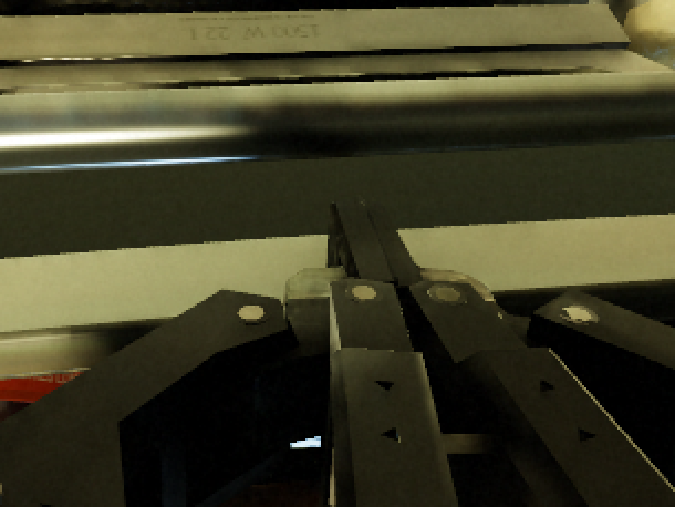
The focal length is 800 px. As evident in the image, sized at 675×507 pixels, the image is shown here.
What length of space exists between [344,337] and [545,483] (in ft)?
0.112

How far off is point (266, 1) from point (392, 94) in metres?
0.240

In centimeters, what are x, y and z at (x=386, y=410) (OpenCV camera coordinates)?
(0.5, 1.7, 9.3)

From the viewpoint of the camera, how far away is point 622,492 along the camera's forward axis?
8.6 centimetres

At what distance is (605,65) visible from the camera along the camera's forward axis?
351 millimetres

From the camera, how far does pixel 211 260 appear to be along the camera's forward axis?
18.3 cm

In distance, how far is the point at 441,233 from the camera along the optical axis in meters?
0.202

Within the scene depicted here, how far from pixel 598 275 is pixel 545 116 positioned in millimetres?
41

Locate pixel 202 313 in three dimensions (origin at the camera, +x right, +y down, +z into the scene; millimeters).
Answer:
(-20, 9, 117)

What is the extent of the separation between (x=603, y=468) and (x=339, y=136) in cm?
8.9

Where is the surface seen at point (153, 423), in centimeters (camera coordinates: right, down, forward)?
(-2.3, 2.1, 9.9)

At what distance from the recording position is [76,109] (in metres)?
0.147

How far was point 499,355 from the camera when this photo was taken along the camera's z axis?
0.346 ft

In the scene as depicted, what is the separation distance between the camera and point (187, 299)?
0.168 meters

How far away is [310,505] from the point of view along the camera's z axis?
242mm

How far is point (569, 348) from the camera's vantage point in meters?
0.124
